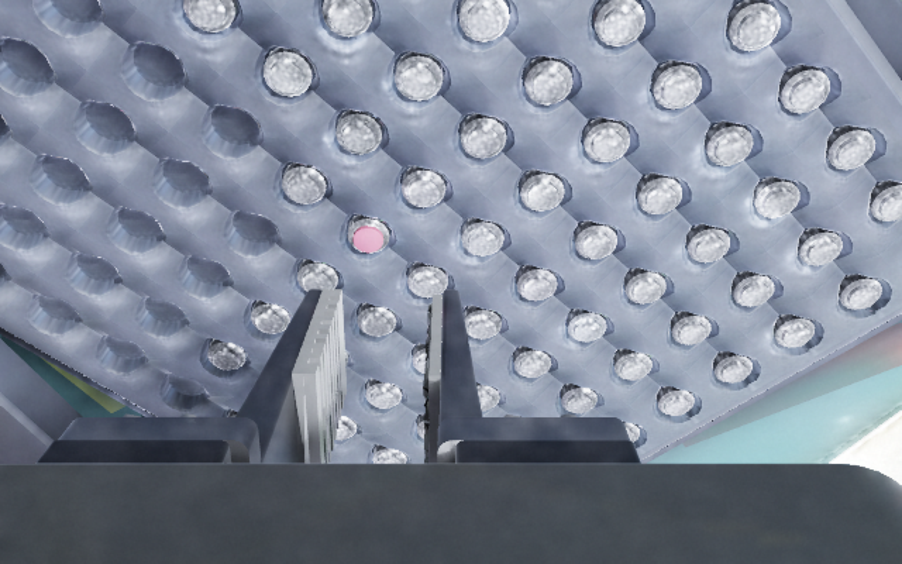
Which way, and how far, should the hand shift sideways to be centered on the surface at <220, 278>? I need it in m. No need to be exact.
Roughly 0.04 m to the left for the surface at <220, 278>.
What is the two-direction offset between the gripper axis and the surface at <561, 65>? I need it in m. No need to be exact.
To line the gripper up with the surface at <561, 65> in its own frame, it should move 0.04 m to the right and 0.06 m up.
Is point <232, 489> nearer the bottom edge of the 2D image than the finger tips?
Yes.
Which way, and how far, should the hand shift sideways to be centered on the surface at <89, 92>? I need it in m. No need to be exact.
Roughly 0.06 m to the left for the surface at <89, 92>.
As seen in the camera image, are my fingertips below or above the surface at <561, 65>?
The fingertips appear below the surface at <561, 65> in the camera image.
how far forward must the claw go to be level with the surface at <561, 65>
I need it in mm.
Around 11 mm to go.
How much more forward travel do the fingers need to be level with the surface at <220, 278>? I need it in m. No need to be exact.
I'd say 0.03 m.
